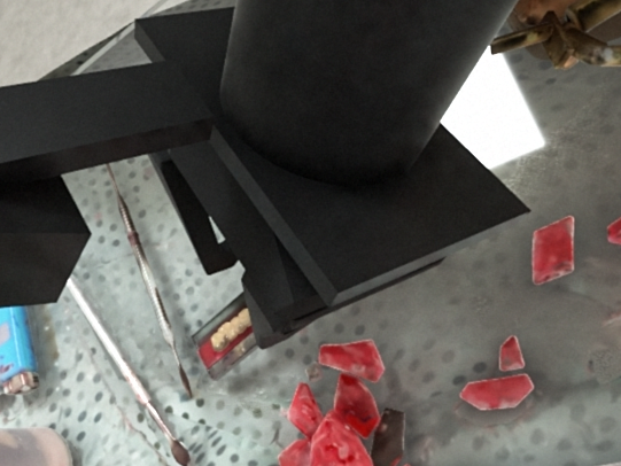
the blue lighter at 8,342 camera distance (mm) = 264
how much farther point 495,206 is than point 161,147 (mm) = 36
point 41,249 depth estimate (mm) = 87
point 76,254 or point 343,215 in front = point 76,254
camera depth of point 343,251 (mm) = 114
depth of point 600,0 (mm) = 151
estimated 3D distance, point 343,215 to the blue lighter at 8,342 (mm) = 243
